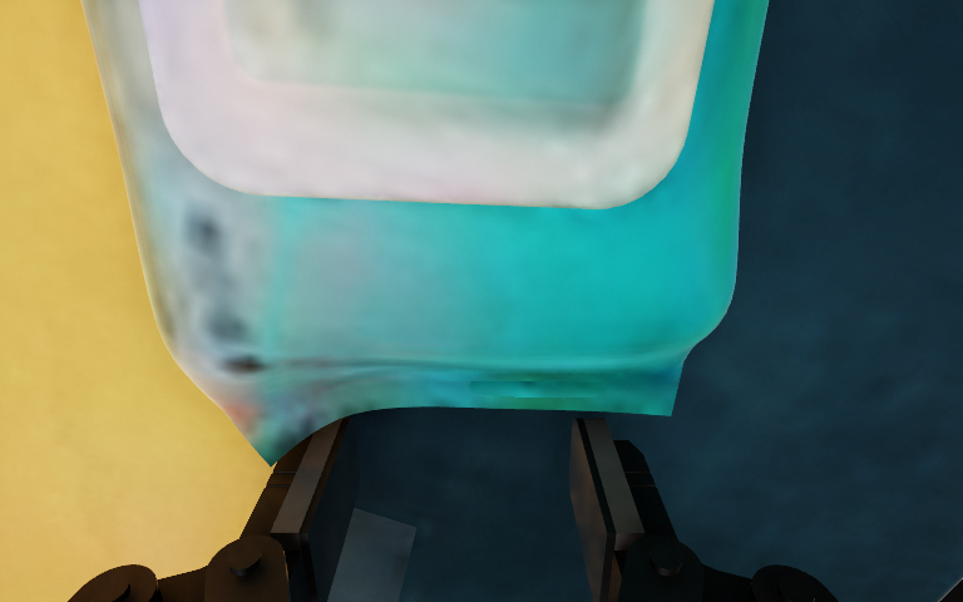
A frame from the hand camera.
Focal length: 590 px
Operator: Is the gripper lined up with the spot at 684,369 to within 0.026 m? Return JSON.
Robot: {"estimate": false}
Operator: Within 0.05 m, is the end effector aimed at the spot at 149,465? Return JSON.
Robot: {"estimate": false}
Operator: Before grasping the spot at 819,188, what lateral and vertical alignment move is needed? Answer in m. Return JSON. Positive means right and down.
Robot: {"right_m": 0.080, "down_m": -0.058}
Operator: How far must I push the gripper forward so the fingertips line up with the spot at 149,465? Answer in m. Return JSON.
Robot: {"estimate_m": 0.011}
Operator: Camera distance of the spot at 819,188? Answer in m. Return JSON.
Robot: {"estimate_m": 0.134}
